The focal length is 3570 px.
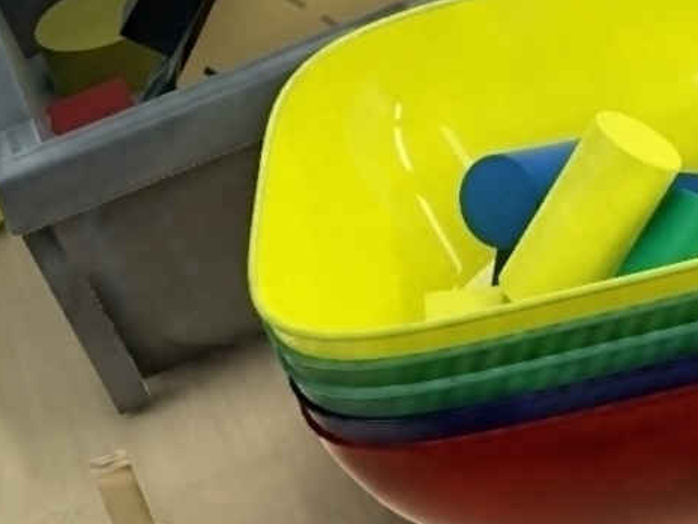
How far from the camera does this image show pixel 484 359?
992mm

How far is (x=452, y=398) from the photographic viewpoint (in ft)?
3.28

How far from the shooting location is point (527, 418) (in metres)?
1.00

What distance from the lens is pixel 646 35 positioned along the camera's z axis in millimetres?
1149

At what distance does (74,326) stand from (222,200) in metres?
0.07

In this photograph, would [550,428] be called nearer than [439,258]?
Yes

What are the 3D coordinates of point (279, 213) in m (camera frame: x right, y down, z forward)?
(-0.021, -0.015, 1.089)

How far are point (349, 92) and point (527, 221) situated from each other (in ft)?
0.30

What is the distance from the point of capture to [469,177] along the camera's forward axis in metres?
1.10

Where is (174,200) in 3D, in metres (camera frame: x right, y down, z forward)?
(-0.058, -0.021, 1.198)

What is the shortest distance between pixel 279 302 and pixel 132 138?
0.431 feet

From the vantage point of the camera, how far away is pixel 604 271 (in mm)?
1055

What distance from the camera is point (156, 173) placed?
1171mm

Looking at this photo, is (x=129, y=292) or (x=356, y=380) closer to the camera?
(x=356, y=380)

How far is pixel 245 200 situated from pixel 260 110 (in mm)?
49

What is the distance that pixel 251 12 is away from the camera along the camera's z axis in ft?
3.94

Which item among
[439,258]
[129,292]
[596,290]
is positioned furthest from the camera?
[129,292]
